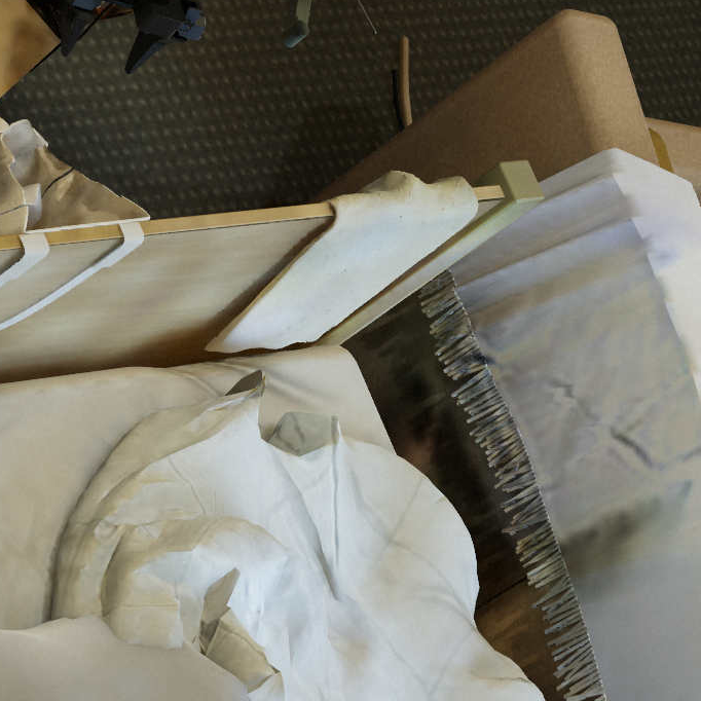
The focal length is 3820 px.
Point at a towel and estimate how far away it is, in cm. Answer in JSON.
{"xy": [322, 272], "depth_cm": 477.8}
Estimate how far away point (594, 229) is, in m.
5.382
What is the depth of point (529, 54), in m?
5.560
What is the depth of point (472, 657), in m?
4.903
